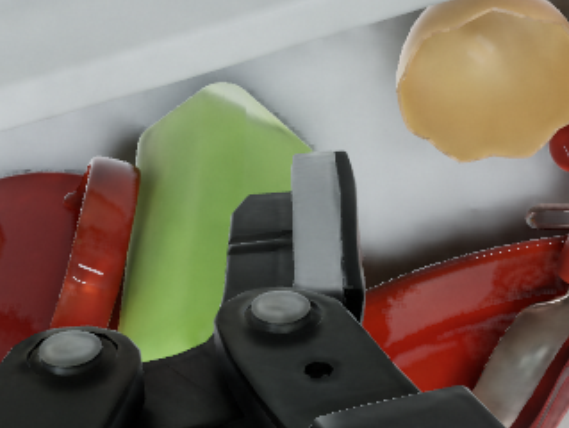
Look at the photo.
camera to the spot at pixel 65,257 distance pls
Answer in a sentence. The depth of the spot at pixel 65,257 is 33.7cm.
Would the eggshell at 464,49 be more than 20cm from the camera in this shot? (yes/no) Yes.
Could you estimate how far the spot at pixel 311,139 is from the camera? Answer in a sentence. From where the picture was taken, the spot at pixel 311,139 is about 35.7cm away.
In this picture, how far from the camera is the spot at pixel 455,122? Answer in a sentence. In camera coordinates, the spot at pixel 455,122 has a depth of 32.6cm.
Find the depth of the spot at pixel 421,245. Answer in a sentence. From the lens, the spot at pixel 421,245 is about 38.5cm away.
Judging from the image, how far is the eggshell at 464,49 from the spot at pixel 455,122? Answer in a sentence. The distance separating the eggshell at 464,49 and the spot at pixel 455,122 is roughly 2.0cm.
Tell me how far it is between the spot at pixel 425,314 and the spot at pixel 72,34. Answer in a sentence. The segment joining the spot at pixel 425,314 and the spot at pixel 72,34 has a length of 13.2cm.
